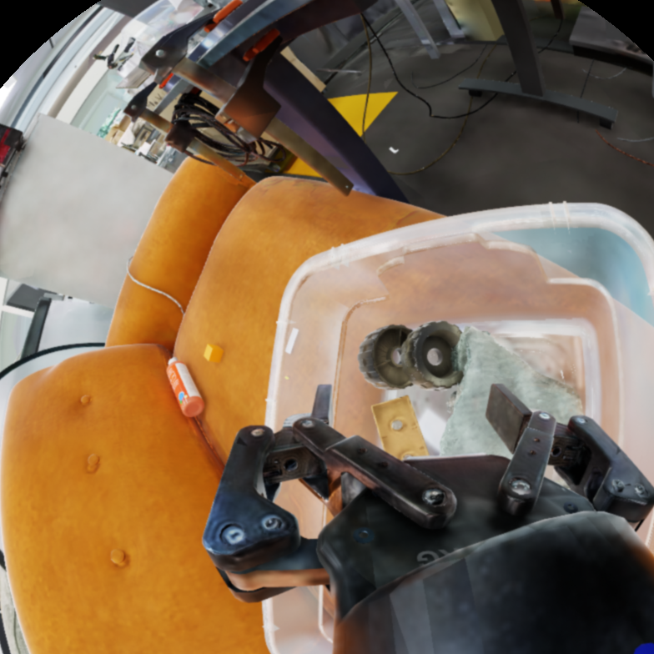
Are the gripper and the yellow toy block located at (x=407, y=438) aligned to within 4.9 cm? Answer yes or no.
no
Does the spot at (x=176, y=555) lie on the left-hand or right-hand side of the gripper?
left
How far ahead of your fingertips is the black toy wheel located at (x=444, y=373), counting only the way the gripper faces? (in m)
0.094 m
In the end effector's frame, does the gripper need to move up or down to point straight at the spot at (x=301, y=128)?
up
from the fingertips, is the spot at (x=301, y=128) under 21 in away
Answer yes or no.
yes
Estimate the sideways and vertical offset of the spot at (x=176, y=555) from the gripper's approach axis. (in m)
left 0.256 m, then down 0.268 m
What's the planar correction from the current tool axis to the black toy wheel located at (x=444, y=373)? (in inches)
right 2.1 in, then down 1.0 in
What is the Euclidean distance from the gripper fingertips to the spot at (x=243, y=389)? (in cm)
38.1 cm
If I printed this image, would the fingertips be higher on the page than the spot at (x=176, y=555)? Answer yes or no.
yes
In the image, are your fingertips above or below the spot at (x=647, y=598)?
above
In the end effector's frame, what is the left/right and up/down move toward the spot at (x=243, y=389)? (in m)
left 0.207 m, then down 0.133 m
